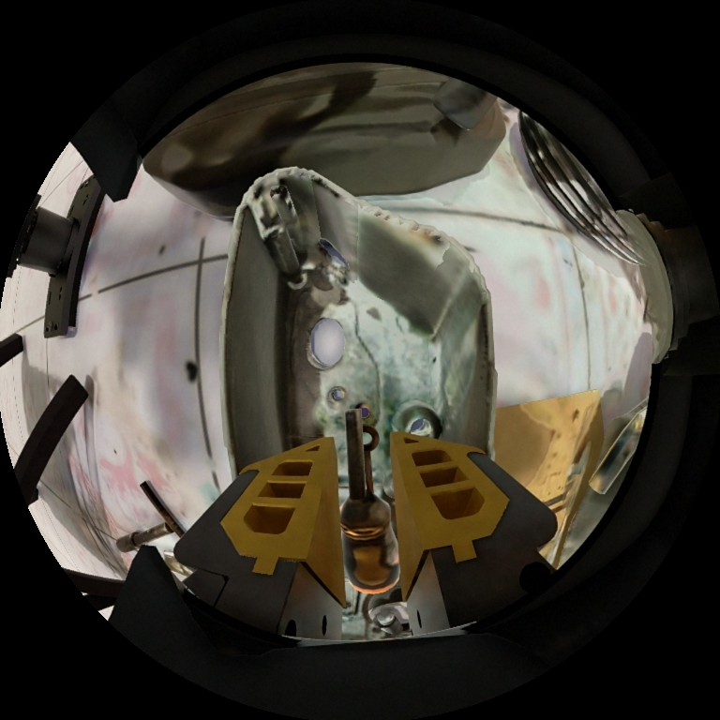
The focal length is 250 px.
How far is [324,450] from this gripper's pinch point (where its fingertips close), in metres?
0.021

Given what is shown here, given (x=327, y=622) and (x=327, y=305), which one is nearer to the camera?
(x=327, y=622)

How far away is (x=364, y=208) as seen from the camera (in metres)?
0.074

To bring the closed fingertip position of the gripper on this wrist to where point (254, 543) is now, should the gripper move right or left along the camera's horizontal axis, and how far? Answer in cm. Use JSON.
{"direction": "left", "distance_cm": 2.0}

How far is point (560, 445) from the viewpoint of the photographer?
14.1 cm

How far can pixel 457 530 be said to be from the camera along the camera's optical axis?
1.36 inches

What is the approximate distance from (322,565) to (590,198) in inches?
9.02

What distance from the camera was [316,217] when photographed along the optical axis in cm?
9.9

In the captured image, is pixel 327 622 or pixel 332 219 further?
pixel 332 219

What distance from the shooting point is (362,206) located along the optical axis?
0.239ft

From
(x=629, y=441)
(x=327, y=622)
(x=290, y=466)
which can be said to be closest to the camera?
(x=327, y=622)

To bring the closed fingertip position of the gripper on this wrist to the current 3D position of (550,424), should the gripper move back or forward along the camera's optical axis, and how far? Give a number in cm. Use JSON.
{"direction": "forward", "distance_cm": 4.5}

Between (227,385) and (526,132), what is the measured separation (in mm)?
258

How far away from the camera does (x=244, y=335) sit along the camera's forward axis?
86 millimetres

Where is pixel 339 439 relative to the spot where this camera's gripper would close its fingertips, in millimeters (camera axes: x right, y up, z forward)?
(-12, -12, 40)

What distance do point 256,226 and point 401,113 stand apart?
0.296 feet

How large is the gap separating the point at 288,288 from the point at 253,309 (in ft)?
0.142

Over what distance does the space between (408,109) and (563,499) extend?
296 mm

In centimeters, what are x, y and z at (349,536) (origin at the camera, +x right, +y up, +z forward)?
(-0.5, -8.7, 10.3)

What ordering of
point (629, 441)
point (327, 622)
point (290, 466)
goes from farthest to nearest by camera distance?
point (629, 441) → point (290, 466) → point (327, 622)

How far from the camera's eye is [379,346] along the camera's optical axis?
5.33 inches

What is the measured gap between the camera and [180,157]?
0.081 metres

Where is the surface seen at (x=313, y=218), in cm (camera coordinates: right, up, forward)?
(-2.1, 6.5, 10.1)

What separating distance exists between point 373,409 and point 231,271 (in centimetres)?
9.6

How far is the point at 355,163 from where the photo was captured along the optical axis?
0.329 feet

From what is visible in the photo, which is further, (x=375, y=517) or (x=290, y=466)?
(x=375, y=517)

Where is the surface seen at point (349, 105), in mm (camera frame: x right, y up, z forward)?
(-5, 125, 77)
